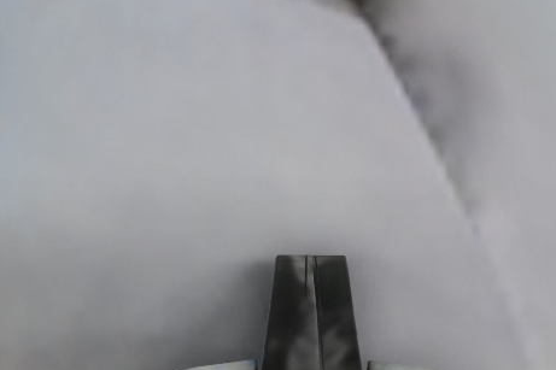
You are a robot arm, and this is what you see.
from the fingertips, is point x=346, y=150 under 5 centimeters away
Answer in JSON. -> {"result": true}
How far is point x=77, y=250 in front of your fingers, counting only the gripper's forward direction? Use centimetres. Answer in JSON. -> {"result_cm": 1.1}
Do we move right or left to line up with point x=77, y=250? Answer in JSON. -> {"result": "left"}
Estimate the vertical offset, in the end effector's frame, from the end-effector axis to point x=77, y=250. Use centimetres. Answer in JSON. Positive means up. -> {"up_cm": 0.5}
